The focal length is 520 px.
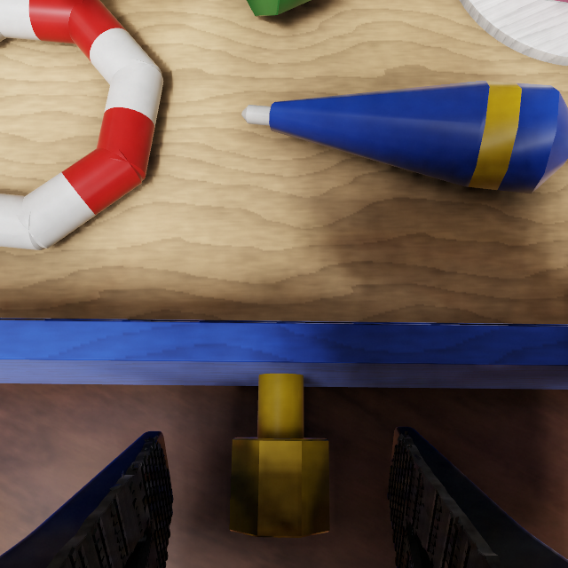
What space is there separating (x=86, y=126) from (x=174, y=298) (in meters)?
0.056

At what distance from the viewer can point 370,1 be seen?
0.510 feet

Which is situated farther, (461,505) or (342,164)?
(342,164)

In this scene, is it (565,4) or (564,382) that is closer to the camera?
(564,382)

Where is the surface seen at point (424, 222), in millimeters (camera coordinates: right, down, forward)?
(37, -16, 137)

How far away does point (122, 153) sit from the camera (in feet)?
0.419

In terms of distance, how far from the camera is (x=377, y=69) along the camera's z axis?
0.149m

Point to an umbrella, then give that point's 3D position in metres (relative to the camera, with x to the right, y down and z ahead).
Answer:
[469,128], at (0.042, -0.036, 0.119)

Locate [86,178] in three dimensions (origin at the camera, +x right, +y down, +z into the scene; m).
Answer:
(-0.047, -0.025, 0.126)

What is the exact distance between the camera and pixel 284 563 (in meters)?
0.127

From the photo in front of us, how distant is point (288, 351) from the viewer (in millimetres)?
84

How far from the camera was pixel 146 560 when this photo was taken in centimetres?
8.0

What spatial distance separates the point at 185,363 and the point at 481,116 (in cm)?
8.6

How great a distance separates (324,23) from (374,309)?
0.284 feet

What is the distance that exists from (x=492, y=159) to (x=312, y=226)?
46 millimetres

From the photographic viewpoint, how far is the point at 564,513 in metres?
0.130

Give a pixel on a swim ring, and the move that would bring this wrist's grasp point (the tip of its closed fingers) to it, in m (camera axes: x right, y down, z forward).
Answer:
(20, 224), offset (-0.061, -0.045, 0.028)

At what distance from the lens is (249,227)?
0.136 m

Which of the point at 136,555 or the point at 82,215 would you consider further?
the point at 82,215
